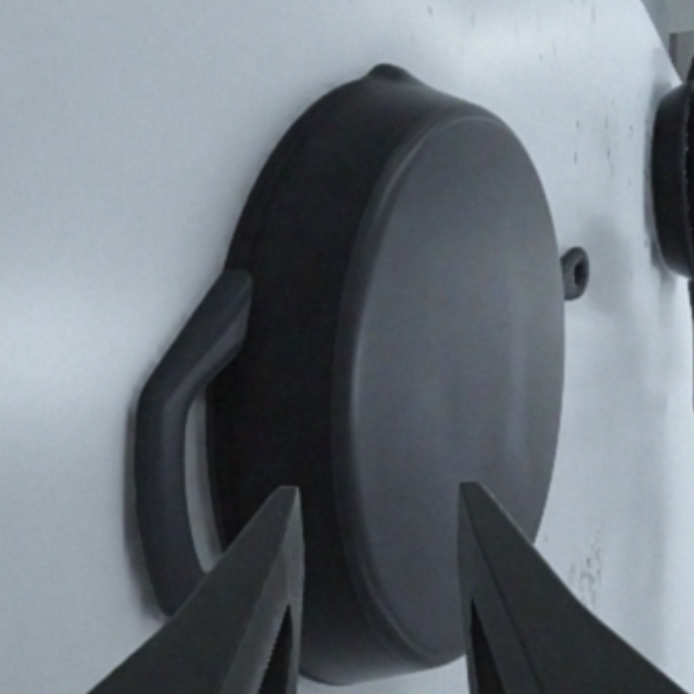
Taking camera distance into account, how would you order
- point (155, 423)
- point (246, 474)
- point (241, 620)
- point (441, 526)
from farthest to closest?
point (441, 526) > point (246, 474) > point (155, 423) > point (241, 620)

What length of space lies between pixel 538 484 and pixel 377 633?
129 millimetres

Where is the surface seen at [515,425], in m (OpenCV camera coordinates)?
(0.068, 0.030, 0.301)

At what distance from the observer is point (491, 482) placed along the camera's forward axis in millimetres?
282

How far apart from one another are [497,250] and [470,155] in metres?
0.04

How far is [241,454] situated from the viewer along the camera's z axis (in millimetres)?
202

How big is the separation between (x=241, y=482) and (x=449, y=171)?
116mm

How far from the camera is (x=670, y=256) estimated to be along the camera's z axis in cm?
73.4

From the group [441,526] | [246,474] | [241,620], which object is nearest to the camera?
[241,620]

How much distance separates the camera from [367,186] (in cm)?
20.8

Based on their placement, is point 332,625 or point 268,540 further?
point 332,625

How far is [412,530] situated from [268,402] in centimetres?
6.5

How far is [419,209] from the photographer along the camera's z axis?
8.73 inches

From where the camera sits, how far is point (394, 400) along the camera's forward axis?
216mm

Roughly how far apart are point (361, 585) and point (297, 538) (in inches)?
4.48

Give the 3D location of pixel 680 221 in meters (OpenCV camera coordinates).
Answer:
(0.321, -0.120, 0.690)

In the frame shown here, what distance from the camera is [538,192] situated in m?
0.31

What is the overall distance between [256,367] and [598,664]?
14.3 centimetres

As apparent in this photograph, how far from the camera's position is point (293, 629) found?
10.0 cm

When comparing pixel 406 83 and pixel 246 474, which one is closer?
pixel 246 474

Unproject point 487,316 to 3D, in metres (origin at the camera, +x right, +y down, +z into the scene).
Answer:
(0.051, -0.012, 0.270)

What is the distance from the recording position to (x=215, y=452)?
203 mm

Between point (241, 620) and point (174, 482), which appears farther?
point (174, 482)
